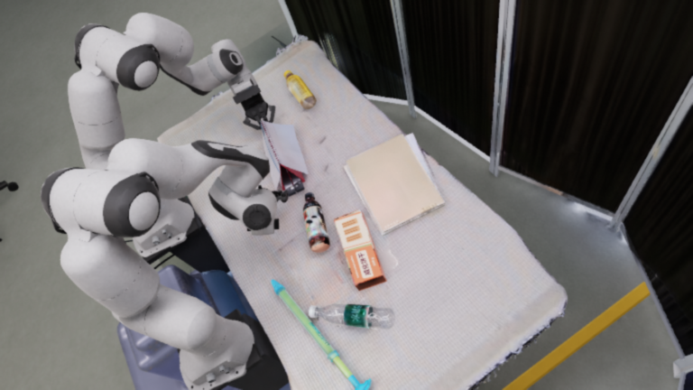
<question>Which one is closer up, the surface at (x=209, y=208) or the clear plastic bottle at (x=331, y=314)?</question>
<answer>the clear plastic bottle at (x=331, y=314)</answer>
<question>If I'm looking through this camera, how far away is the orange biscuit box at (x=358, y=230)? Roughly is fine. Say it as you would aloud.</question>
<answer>one hundred thirty-eight centimetres</answer>
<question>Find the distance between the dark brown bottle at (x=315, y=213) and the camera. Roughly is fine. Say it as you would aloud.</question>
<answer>one hundred forty-one centimetres</answer>
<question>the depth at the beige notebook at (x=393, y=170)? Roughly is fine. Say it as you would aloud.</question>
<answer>one hundred forty-seven centimetres</answer>
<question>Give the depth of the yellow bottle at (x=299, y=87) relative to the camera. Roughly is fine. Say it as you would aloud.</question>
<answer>one hundred sixty-nine centimetres</answer>
